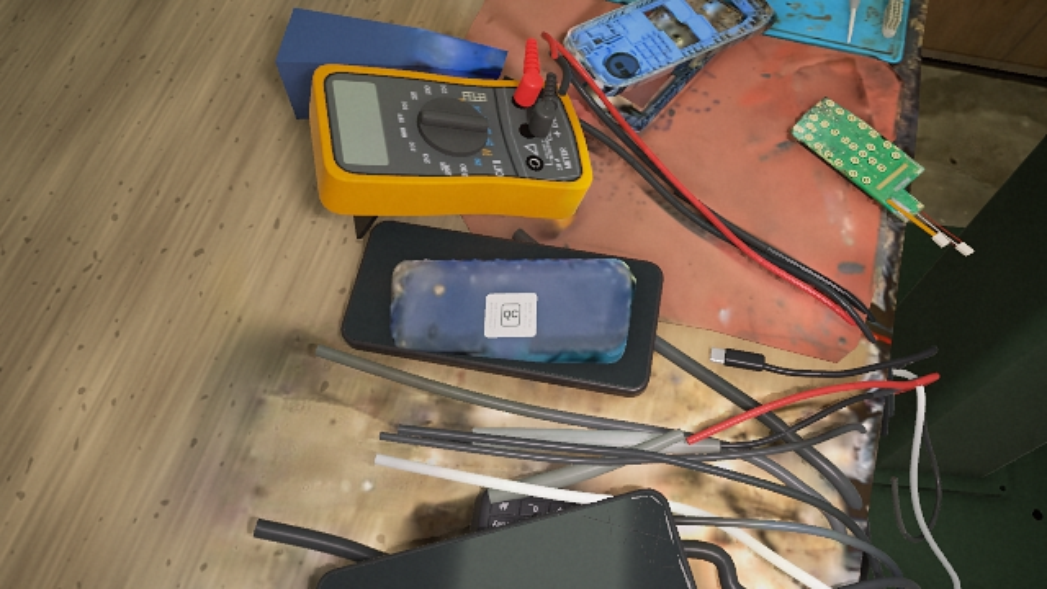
Does the dark blue device casing at (467, 303) surpass 10 centimeters in width? Write 1 for yes and 0 for no.
0
Bigger in real life: the black smartphone at (416, 241) or the dark blue device casing at (467, 303)?
black smartphone
Depth estimate for the black smartphone at (416, 241), please. I need it in cm. Number only.
46.3
